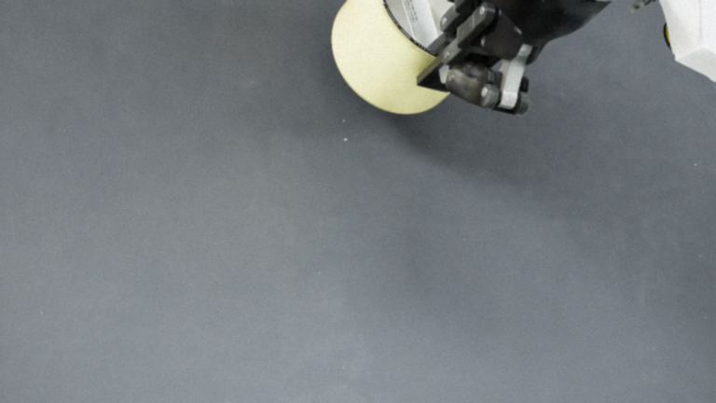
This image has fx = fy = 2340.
is the spot at pixel (511, 70) further away than 1.8 meters from cam
(yes/no)
no
Estimate how far from the lens the spot at pixel (77, 295) is. Answer in m. A rough figure will do. Number only.
1.4
Judging from the image, how far is the spot at pixel (511, 70) from the spot at pixel (227, 187)? Answer in m. A rough figure will do. Number only.
0.2
How far does the spot at pixel (227, 187) lie from the point of view of this shot? Answer in m. A rough figure will do. Number only.
1.4
Depth estimate for the spot at pixel (503, 110), please. Answer in m. A rough figure will do. Number only.
1.3
